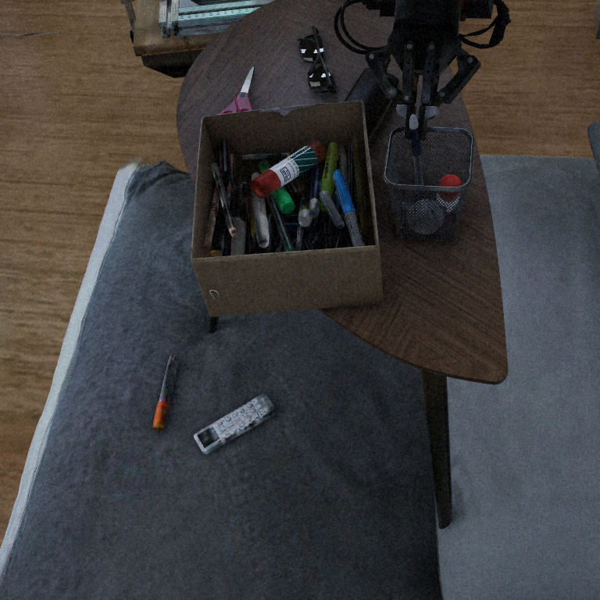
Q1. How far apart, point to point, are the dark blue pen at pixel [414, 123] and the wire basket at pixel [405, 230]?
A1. roughly 0.13 m

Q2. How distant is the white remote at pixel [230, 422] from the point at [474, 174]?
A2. roughly 0.61 m

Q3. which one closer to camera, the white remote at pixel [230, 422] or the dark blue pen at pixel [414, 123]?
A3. the dark blue pen

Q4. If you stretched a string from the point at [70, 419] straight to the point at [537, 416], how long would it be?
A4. roughly 0.79 m

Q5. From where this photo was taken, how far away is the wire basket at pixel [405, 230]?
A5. roughly 1.10 m

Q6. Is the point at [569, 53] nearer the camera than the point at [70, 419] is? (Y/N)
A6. N

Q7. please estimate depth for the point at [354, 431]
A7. roughly 1.50 m

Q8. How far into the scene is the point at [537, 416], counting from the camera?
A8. roughly 1.32 m

